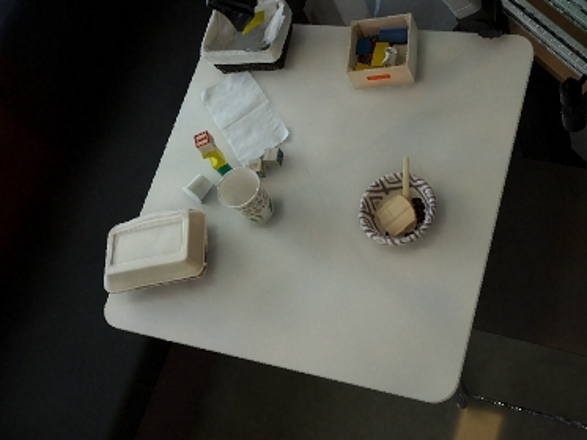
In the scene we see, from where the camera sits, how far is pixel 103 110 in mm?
2335

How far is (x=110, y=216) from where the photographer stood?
85.81 inches

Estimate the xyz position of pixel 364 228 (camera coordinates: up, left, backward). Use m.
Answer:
(-0.016, -0.135, -1.578)

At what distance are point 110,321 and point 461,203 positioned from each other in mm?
759

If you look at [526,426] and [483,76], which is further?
[526,426]

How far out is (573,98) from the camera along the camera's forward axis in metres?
1.207

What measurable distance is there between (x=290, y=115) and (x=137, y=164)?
59.2 centimetres

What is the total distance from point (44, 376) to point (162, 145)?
0.654 meters

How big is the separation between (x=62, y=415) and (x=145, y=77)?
93.3 cm

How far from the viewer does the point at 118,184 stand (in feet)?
7.254

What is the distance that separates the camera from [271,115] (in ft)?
5.931

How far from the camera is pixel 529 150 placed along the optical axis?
200.5 centimetres

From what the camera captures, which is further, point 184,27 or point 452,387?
point 184,27

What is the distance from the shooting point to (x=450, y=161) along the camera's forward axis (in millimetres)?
1612

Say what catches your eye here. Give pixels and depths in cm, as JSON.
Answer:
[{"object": "wooden box", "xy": [376, 77], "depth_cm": 170.8}, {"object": "patterned paper bowl", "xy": [369, 217], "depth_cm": 160.1}, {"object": "white folded napkin", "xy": [227, 104], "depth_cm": 186.2}, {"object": "takeout clamshell box", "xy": [132, 245], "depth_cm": 170.7}, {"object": "patterned paper cup", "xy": [239, 197], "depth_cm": 170.1}]

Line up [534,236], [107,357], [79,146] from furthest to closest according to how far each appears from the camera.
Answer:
1. [79,146]
2. [107,357]
3. [534,236]

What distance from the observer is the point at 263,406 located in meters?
2.344

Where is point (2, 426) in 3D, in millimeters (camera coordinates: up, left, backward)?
(-500, 703, -2047)
